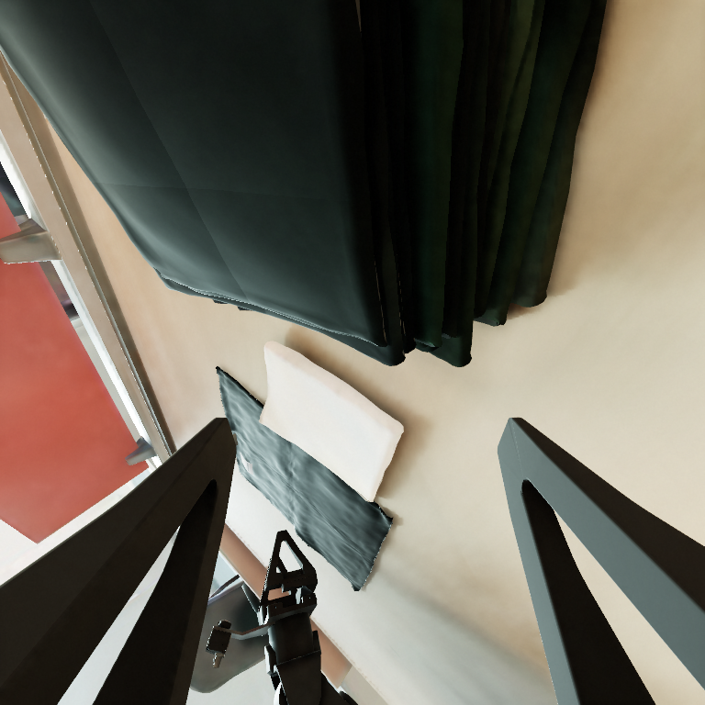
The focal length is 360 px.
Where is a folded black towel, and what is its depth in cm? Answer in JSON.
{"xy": [553, 92], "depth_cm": 13.0}
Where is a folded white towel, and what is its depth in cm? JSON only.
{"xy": [371, 445], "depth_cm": 32.7}
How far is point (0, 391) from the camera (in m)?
0.68
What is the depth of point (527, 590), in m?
0.31
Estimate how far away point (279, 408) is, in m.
0.41
